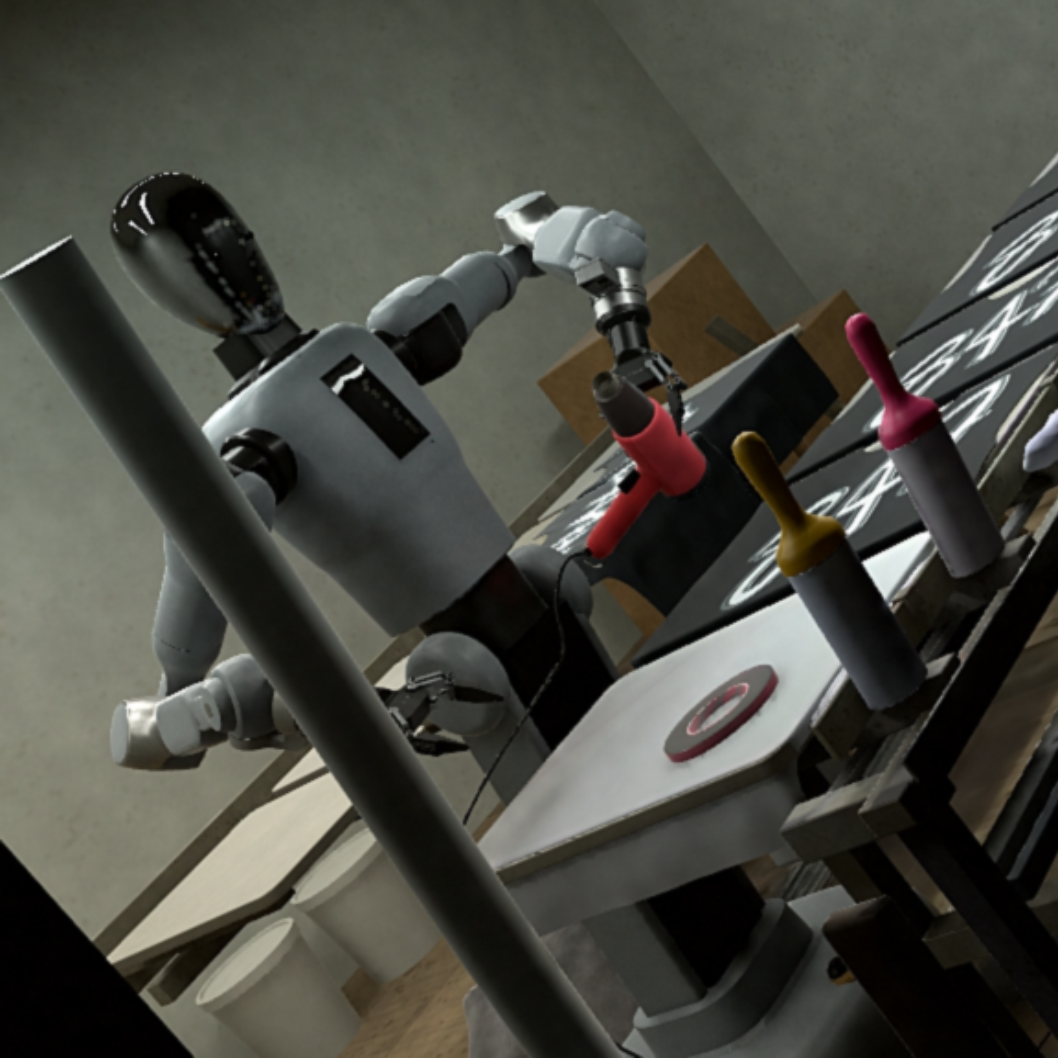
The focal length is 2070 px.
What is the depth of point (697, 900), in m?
2.815
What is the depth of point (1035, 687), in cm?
396.1
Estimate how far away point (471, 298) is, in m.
2.881
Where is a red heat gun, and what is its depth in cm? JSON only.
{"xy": [673, 469], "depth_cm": 265.0}
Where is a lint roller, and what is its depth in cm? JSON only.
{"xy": [862, 621], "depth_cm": 188.2}
